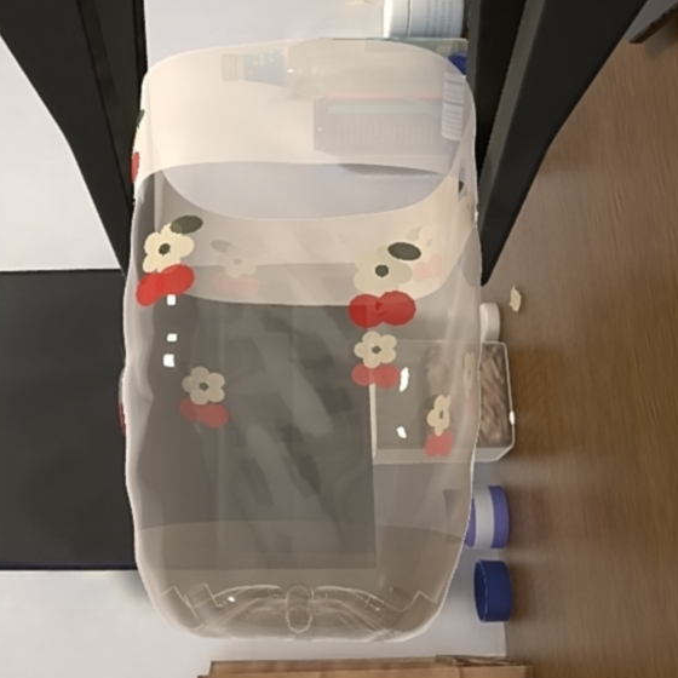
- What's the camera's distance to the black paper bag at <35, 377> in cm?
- 68 cm
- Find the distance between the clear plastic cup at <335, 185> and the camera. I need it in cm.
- 13 cm
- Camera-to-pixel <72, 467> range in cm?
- 67 cm
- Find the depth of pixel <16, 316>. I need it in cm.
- 69 cm
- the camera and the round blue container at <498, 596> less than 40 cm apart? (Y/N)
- N
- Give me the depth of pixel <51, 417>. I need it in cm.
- 68 cm
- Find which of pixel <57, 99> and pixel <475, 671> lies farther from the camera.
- pixel <475, 671>
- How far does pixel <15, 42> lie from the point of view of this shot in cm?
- 12 cm
